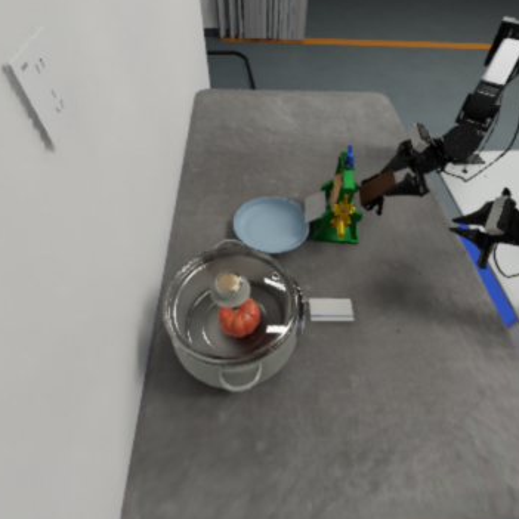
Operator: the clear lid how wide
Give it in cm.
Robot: 23.2
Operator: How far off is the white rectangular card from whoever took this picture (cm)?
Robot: 76.8
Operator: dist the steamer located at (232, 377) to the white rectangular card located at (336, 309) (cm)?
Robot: 28.6
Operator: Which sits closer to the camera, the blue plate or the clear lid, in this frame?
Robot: clear lid
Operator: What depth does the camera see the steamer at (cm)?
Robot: 58.3
